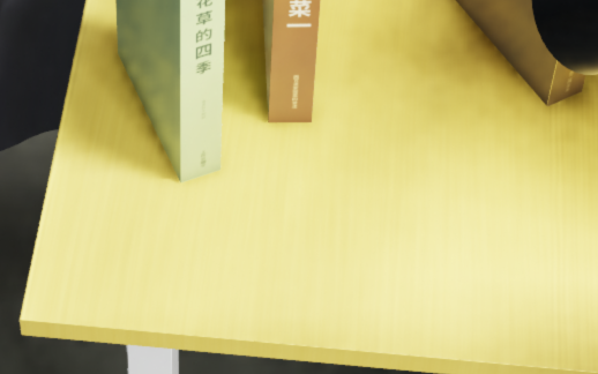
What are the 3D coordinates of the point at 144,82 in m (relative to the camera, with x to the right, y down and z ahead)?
(-0.142, -0.097, 1.748)

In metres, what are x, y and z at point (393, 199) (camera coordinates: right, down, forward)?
(0.085, 0.011, 1.728)

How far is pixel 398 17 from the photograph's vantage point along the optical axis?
1.867 meters

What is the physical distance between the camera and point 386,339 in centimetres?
163.3

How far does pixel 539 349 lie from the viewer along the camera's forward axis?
5.362 feet

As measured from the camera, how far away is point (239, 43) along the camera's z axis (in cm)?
183.8

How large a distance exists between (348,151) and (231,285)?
187 mm

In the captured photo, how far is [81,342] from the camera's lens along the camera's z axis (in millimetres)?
2514

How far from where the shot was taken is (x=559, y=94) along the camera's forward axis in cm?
179.8

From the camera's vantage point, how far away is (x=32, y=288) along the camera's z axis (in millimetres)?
1649

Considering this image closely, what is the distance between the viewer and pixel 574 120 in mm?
1795
